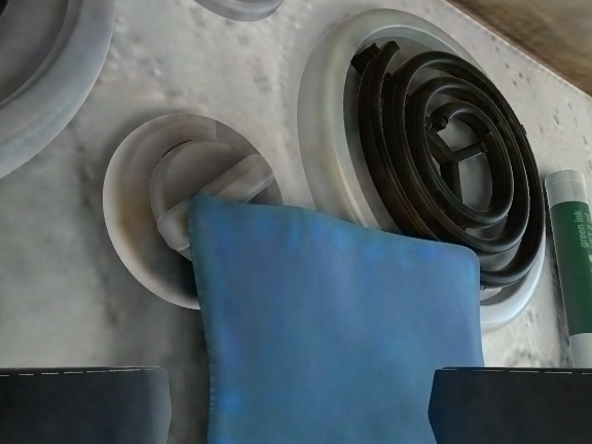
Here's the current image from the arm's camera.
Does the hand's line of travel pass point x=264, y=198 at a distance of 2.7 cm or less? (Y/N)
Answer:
Y
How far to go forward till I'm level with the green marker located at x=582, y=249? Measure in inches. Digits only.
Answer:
5.3
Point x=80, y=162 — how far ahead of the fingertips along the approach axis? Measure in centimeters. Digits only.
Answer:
4.9
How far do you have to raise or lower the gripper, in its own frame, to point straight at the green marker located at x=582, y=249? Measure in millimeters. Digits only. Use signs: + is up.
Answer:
-49
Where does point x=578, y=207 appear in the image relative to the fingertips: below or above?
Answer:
above
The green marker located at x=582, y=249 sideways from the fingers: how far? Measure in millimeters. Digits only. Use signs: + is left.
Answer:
-134
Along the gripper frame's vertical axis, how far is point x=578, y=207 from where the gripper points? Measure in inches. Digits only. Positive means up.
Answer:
-1.4
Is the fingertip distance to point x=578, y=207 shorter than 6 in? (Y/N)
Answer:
N
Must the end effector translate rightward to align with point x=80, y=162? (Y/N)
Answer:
N
